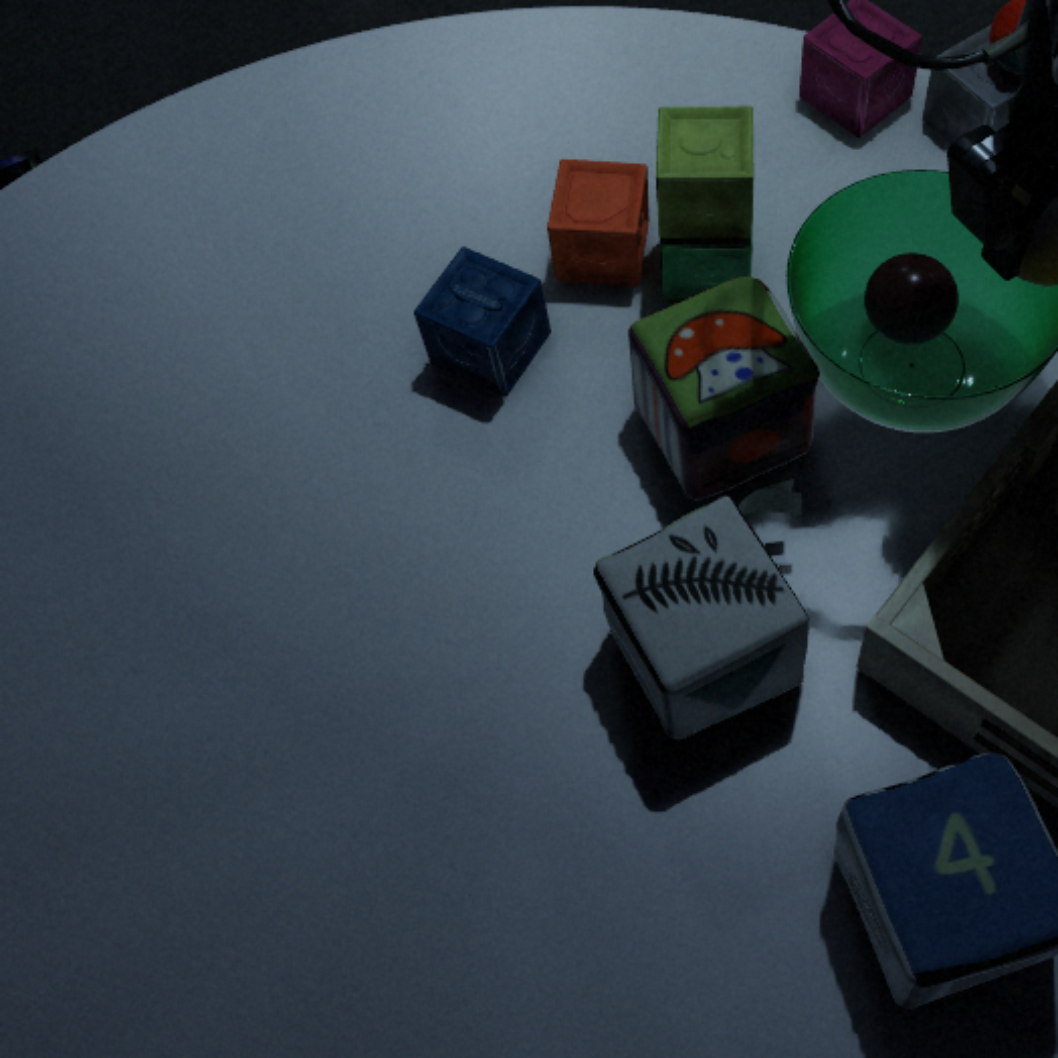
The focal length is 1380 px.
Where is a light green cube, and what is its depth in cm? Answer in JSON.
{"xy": [689, 154], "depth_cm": 76.6}
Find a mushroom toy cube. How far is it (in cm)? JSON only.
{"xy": [713, 380], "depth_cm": 71.2}
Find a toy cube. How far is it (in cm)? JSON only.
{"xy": [956, 917], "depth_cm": 57.0}
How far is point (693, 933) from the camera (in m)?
0.65
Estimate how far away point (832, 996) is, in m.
0.63
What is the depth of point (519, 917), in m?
0.66
